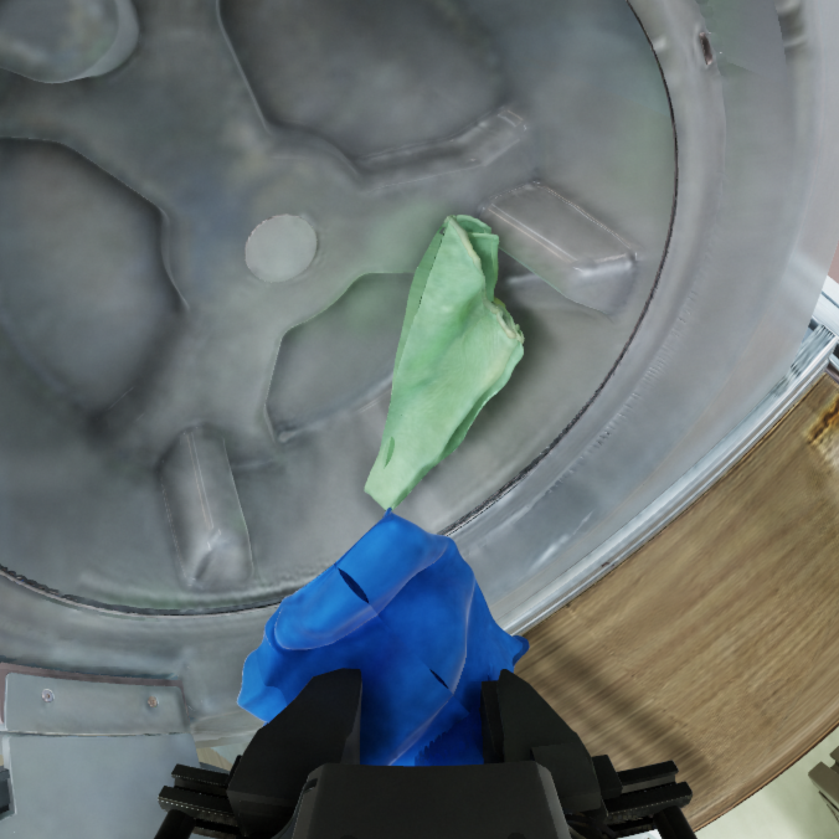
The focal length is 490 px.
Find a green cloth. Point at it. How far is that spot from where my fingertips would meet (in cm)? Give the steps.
Where the fingertips would meet: at (418, 694), depth ≈ 11.1 cm
Green cloth: at (473, 365), depth ≈ 17.9 cm
Ahead = object depth - fingertip depth = 17.9 - 11.1 = 6.8 cm
Right of the fingertips ≈ 2.1 cm
Down from the fingertips ≈ -9.1 cm
Distance = sqrt(ahead^2 + right^2 + down^2) = sqrt(6.8^2 + 2.1^2 + (-9.1)^2) = 11.6 cm
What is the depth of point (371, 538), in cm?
9.2
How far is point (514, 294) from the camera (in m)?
0.217
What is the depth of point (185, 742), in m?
0.137
